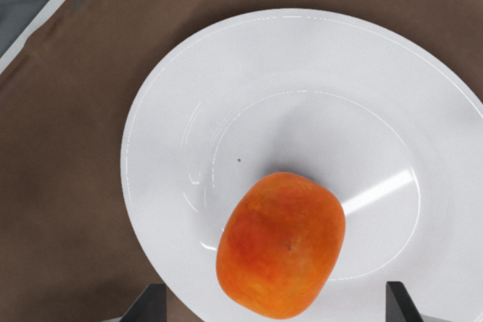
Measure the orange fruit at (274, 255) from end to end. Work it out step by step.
Real span ≈ 7.2 cm
Edges: (248, 309), (312, 181)
Span in pixels = √((312 - 248)² + (309 - 181)²) = 143 px
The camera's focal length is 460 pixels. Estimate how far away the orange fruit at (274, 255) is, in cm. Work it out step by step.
Depth = focal length × real span / span in pixels = 460 × 7.2 / 143 = 23.2 cm
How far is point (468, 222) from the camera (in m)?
0.238
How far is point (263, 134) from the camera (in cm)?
27.1
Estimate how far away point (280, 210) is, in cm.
22.2
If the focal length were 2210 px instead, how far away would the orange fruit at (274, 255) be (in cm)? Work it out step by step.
Depth = focal length × real span / span in pixels = 2210 × 7.2 / 143 = 111.3 cm
